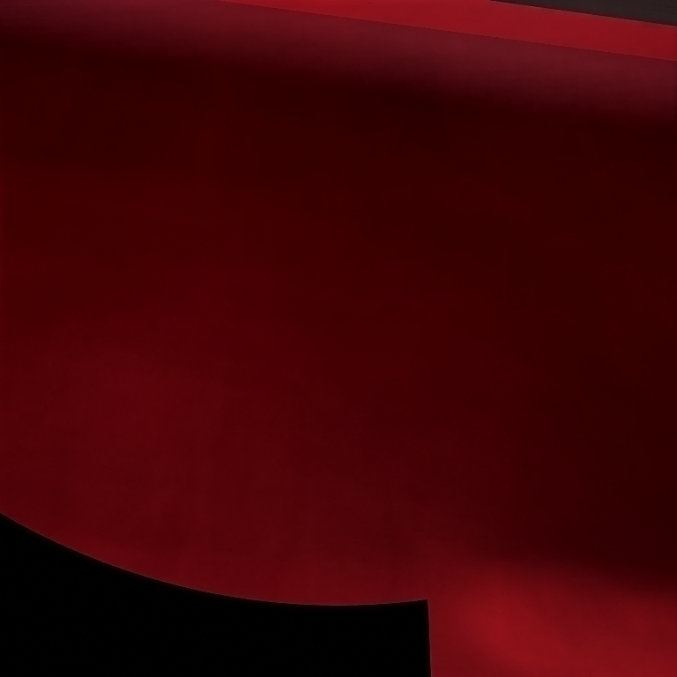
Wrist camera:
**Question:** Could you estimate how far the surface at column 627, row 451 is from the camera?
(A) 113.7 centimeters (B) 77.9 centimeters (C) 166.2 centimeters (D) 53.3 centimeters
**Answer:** (B)

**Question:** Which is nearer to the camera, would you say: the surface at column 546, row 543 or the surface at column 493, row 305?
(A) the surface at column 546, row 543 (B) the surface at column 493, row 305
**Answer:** (A)

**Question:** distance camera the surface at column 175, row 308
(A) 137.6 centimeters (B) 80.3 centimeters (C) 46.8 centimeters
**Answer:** (B)

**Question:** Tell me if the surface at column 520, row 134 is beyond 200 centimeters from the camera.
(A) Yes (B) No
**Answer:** (B)

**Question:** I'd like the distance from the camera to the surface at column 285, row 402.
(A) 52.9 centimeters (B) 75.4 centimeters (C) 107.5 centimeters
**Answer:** (B)

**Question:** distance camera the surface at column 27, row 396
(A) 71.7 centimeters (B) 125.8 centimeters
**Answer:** (A)

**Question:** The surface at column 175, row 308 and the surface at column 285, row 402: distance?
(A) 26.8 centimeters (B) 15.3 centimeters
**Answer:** (B)

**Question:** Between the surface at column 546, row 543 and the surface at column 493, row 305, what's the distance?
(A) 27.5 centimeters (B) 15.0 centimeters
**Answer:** (A)

